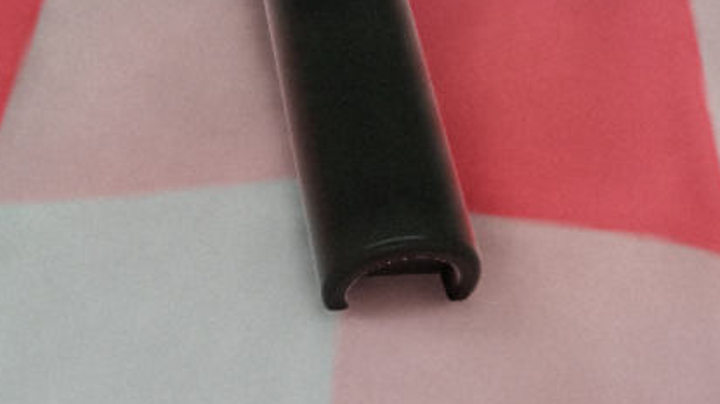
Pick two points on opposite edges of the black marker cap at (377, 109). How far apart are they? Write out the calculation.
True size: about 1.5 cm
Edge pixels: (288, 128), (435, 98)
Size in the image = sqrt((435 - 288)^2 + (128 - 98)^2) = 150 px
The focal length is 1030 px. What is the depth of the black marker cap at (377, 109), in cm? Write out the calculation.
Distance = focal length * true size / size in the image = 1030 * 1.5 / 150 = 10.3 cm
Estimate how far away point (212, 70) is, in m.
0.116
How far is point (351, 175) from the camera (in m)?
0.092
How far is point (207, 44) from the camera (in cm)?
11.9
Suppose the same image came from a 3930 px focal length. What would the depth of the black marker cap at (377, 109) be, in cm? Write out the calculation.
Distance = focal length * true size / size in the image = 3930 * 1.5 / 150 = 39.3 cm
